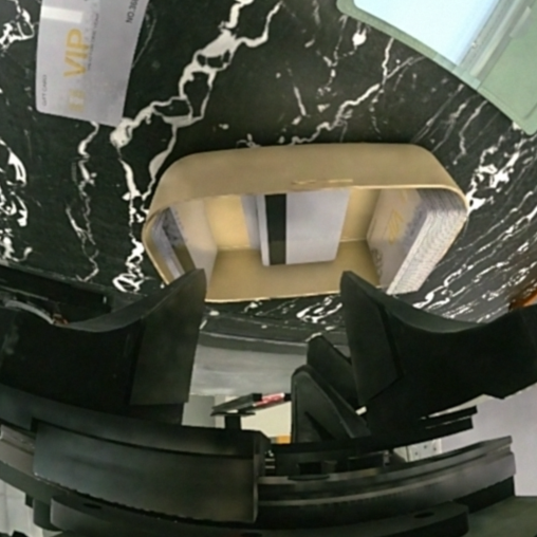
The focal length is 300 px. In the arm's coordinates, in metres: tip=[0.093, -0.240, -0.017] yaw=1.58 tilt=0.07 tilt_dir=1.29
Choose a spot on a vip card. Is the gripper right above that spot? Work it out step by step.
Vip card: at (90, 8)
Going straight down, the gripper lands at: (265, 200)
Offset right in the image ≈ -0.073 m
Offset up in the image ≈ 0.116 m
Image right, in the arm's axes = (cos(yaw), sin(yaw)) = (cos(1.58), sin(1.58)) = (-0.009, 1.000)
Image up, in the arm's axes = (-sin(yaw), cos(yaw)) = (-1.000, -0.009)
Move = offset right × image right + offset up × image up = -0.073 × (-0.009, 1.000) + 0.116 × (-1.000, -0.009) = (-0.115, -0.074) m
New position = tip + move = (0.093, -0.240) + (-0.115, -0.074) = (-0.022, -0.314) m
Length of the move = √((-0.115)² + (-0.074)²) = 0.137 m
Lined up (within 0.02 m)? 0.137 ≥ 0.02, so no
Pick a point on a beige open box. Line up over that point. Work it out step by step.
Beige open box: at (246, 266)
Going straight down, the gripper lands at: (265, 200)
Offset right in the image ≈ -0.017 m
Offset up in the image ≈ -0.068 m
Image right, in the arm's axes = (cos(yaw), sin(yaw)) = (cos(1.58), sin(1.58)) = (-0.009, 1.000)
Image up, in the arm's axes = (-sin(yaw), cos(yaw)) = (-1.000, -0.009)
Move = offset right × image right + offset up × image up = -0.017 × (-0.009, 1.000) + (-0.068) × (-1.000, -0.009) = (0.068, -0.016) m
New position = tip + move = (0.093, -0.240) + (0.068, -0.016) = (0.161, -0.256) m
Length of the move = √(0.068² + (-0.016)²) = 0.070 m
Lined up before the move (within 0.02 m)? 0.070 ≥ 0.02, so no
